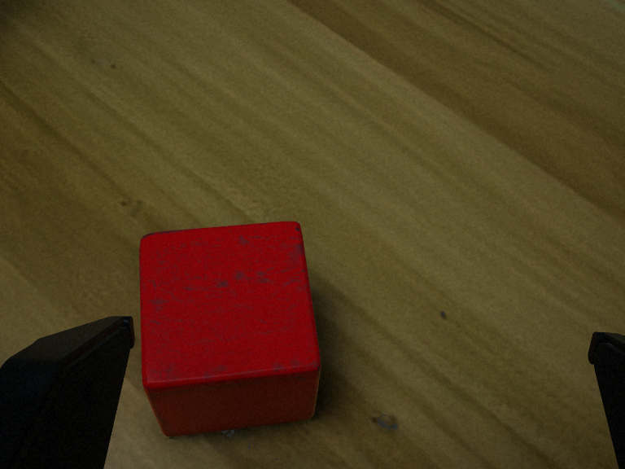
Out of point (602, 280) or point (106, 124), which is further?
point (106, 124)

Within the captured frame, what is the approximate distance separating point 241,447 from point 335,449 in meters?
0.025

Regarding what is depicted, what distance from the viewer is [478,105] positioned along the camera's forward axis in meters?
0.263

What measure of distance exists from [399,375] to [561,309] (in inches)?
2.13

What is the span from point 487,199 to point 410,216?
0.027 meters

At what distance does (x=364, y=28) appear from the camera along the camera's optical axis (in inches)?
11.00

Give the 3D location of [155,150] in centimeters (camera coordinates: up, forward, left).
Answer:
(2.8, 24.6, 5.1)

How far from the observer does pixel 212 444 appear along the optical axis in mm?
198

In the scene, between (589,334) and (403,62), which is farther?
(403,62)

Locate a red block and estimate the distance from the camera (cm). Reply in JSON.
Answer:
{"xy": [260, 355], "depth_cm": 16.9}

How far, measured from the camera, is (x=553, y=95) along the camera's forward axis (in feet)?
0.875

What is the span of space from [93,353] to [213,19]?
19.8 cm

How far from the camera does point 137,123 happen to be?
252 millimetres

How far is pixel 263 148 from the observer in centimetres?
24.9

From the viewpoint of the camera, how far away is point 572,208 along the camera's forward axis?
0.242m

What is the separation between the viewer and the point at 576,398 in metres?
0.210

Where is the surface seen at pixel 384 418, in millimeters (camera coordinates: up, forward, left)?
(-50, 204, -20)

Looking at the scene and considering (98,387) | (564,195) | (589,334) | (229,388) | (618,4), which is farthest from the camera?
(618,4)
